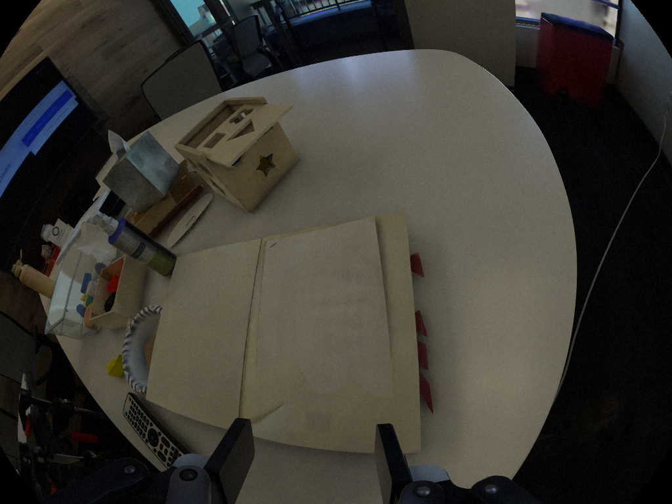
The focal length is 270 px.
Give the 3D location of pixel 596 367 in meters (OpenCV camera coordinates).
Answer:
(1.007, 0.448, 0.610)

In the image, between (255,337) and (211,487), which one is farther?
(255,337)

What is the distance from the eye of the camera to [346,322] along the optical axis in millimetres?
246

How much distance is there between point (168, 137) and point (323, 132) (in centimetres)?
83.1

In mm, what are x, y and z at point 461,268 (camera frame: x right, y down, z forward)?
(141, 18, 279)

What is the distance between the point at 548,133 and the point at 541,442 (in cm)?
166.2

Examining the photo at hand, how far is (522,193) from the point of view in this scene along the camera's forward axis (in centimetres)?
29.4

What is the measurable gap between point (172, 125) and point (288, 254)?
1152 mm

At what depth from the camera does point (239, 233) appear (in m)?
0.42

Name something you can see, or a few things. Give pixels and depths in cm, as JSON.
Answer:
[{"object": "thick book", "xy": [218, 296], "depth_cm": 32.0}, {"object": "wooden shape sorter box", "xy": [230, 136], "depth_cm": 34.2}, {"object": "cream pages", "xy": [311, 319], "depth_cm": 25.9}, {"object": "spray bottle", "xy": [151, 251], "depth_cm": 39.1}, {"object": "tissue box", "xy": [140, 179], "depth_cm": 43.8}]

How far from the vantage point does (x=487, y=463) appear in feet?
0.56

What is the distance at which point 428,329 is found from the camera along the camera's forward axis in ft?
0.85

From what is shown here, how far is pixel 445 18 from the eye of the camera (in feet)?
3.67

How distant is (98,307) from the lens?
420mm

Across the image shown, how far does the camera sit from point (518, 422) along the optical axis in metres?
0.18

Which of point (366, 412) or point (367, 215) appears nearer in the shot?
point (366, 412)

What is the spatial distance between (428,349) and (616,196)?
5.261 ft

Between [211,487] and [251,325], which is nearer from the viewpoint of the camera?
[211,487]
